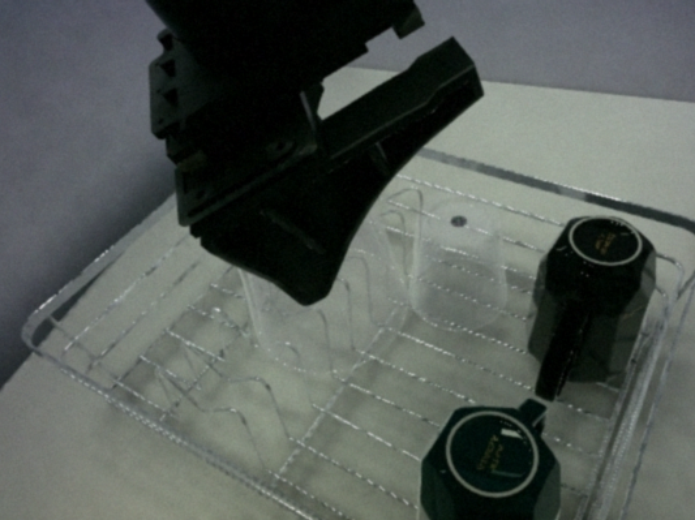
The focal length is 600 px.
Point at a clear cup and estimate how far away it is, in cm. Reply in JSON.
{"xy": [447, 240], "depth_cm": 44.1}
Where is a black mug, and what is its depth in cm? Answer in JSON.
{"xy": [584, 296], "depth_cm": 39.1}
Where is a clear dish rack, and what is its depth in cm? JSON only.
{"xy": [180, 437], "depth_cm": 35.1}
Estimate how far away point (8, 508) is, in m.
0.453
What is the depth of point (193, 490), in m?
0.449
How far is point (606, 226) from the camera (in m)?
0.410
